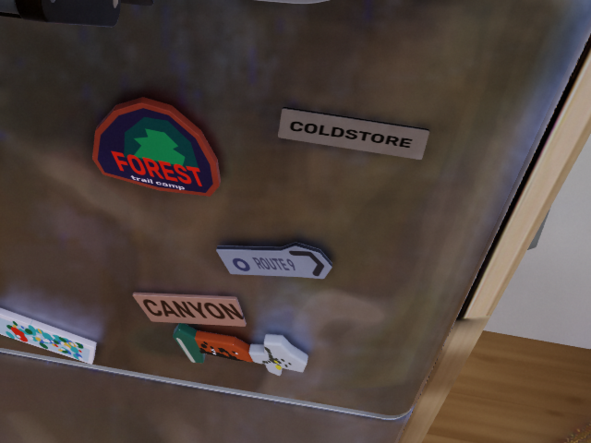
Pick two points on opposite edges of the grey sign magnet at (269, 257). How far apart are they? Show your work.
Actual size: about 7.7 cm
Endpoints: (219, 255), (330, 261)
Size in the image = sqrt((330 - 219)^2 + (261 - 255)^2) = 111 px
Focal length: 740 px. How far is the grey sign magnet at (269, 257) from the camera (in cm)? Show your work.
Depth = focal length * actual size / size in the image = 740 * 7.7 / 111 = 51.3 cm
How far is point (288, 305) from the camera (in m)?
0.56
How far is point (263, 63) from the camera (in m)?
0.37
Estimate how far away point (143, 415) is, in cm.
81.2
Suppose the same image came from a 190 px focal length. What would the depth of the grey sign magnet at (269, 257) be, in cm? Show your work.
Depth = focal length * actual size / size in the image = 190 * 7.7 / 111 = 13.2 cm
